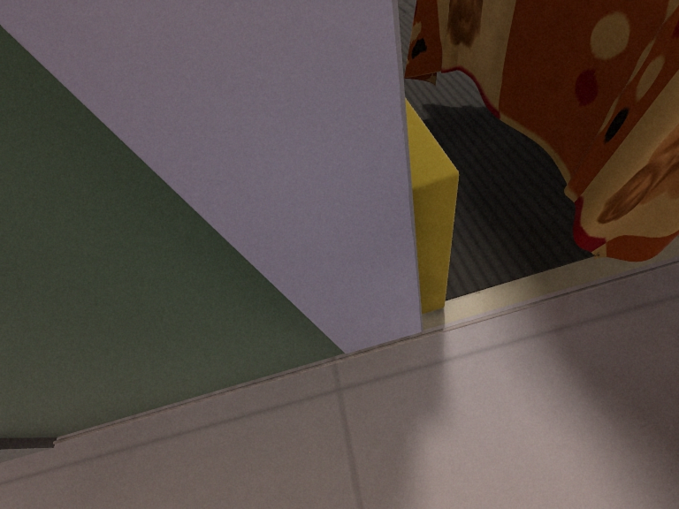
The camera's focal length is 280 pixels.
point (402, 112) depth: 12.0 cm
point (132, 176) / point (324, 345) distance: 27.9 cm
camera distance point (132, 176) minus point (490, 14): -23.9 cm
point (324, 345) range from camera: 34.8 cm
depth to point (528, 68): 31.8 cm
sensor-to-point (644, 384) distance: 29.4 cm
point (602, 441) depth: 28.0 cm
